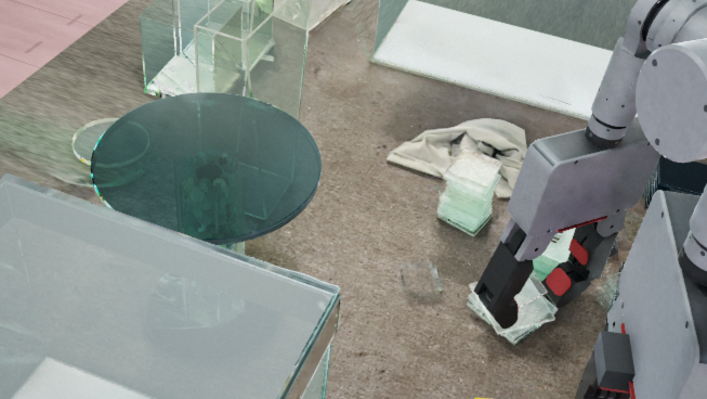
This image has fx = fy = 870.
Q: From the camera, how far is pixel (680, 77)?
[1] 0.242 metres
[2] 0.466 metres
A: [2]
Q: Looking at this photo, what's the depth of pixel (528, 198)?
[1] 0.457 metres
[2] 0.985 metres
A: [2]
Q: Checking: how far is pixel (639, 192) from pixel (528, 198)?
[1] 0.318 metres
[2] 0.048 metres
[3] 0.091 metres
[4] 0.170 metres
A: [4]
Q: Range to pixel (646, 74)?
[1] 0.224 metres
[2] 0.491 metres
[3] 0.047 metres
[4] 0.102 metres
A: [2]
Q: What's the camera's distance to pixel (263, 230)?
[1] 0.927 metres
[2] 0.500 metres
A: [1]
